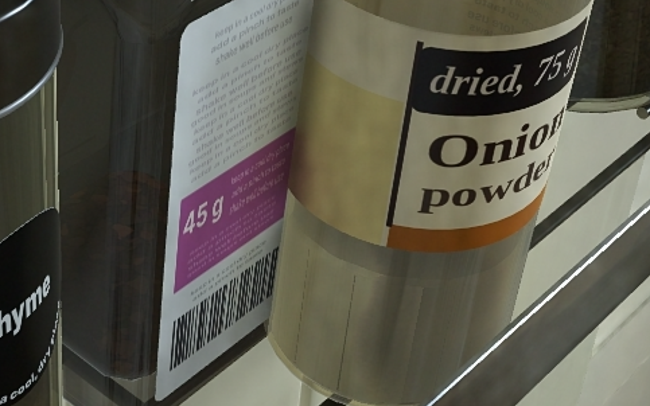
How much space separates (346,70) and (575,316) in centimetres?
8.1

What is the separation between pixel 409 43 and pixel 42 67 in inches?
2.00

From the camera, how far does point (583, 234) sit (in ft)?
1.451

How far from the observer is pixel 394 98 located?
189mm

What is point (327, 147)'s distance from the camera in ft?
0.658

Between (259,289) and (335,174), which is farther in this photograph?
(259,289)

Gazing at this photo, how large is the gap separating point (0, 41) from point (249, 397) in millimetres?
215

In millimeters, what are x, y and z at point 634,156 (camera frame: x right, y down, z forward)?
(67, -10, 298)

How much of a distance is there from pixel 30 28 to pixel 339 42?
51 millimetres

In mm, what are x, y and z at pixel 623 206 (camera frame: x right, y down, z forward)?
(100, 1, 462)

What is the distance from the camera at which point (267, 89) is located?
0.635 ft

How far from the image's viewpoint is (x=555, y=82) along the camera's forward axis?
19.5 cm

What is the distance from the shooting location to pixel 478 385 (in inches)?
8.78

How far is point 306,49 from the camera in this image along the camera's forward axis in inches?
7.75

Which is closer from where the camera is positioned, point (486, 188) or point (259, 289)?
point (486, 188)

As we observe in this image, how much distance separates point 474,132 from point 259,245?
43 millimetres

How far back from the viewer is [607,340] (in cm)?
102.3

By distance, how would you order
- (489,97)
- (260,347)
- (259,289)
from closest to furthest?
1. (489,97)
2. (259,289)
3. (260,347)

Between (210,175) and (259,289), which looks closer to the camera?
(210,175)

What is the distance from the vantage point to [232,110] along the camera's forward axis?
7.44 inches

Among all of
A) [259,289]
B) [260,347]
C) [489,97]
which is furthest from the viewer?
[260,347]

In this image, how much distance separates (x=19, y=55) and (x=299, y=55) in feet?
0.175

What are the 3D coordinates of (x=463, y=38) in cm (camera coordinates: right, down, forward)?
(1.8, -2.2, 18.2)
